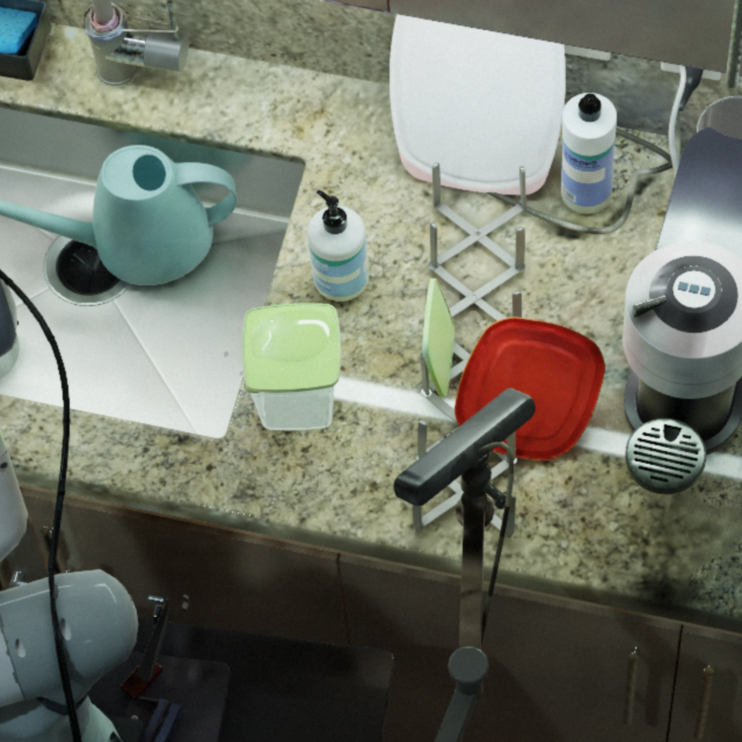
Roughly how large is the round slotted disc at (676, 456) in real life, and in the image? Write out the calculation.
True span: about 9.0 cm
Edges: (624, 456), (705, 456)
Apparent span = 705 - 624 = 81 px
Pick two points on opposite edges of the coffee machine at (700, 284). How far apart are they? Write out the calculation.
True span: about 32.4 cm
Edges: (668, 418), (737, 138)
Apparent span = sqrt((737 - 668)^2 + (418 - 138)^2) = 288 px
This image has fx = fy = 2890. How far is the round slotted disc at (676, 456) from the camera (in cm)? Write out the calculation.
Distance from the camera = focal length * true span / apparent span = 2890 * 9.0 / 81 = 321.1 cm
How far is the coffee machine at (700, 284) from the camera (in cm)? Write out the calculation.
Distance from the camera = focal length * true span / apparent span = 2890 * 32.4 / 288 = 325.1 cm
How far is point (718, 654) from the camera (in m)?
3.360
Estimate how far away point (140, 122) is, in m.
3.532
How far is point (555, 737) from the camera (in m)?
3.733
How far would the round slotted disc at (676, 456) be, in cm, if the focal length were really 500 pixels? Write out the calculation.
Distance from the camera = focal length * true span / apparent span = 500 * 9.0 / 81 = 55.6 cm
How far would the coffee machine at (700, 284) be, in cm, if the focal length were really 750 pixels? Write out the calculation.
Distance from the camera = focal length * true span / apparent span = 750 * 32.4 / 288 = 84.4 cm
